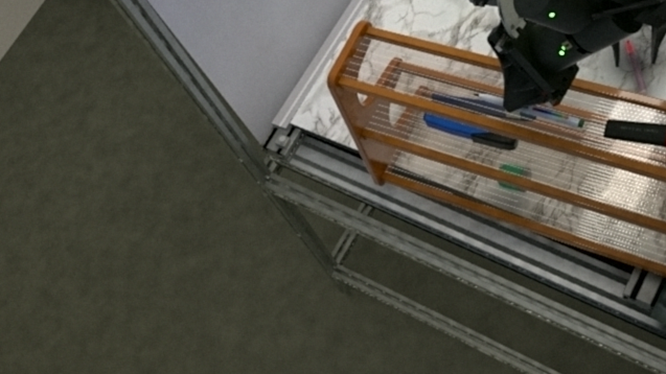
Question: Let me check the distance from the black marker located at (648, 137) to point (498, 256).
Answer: About 41 centimetres

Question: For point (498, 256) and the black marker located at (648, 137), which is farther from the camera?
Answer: Point (498, 256)

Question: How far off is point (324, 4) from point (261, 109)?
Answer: About 22 centimetres

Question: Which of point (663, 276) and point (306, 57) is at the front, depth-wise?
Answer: Point (663, 276)

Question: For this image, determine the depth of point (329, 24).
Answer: About 151 centimetres

